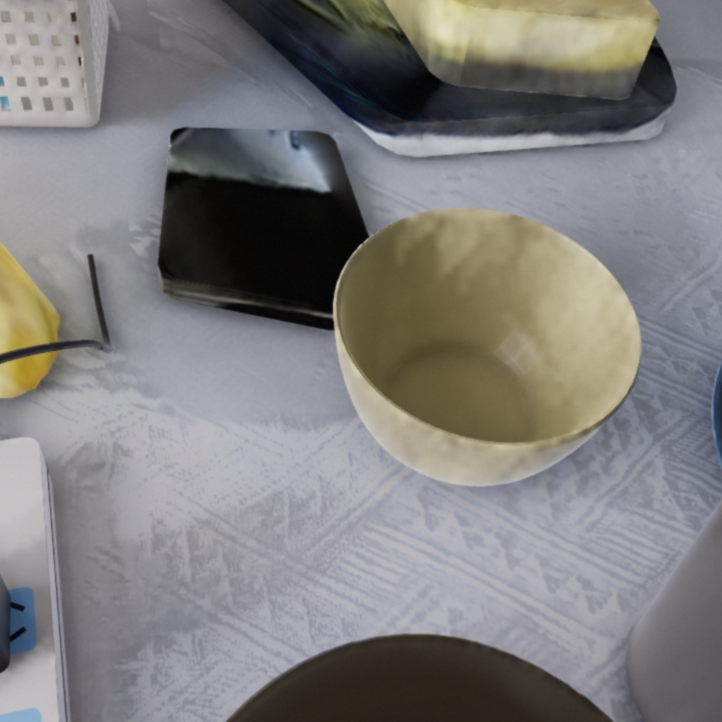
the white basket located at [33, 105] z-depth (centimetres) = 48.5
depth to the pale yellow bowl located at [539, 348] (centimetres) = 41.4
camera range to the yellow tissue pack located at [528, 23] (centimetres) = 48.2
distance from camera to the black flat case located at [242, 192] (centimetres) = 46.3
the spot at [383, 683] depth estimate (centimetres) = 25.1
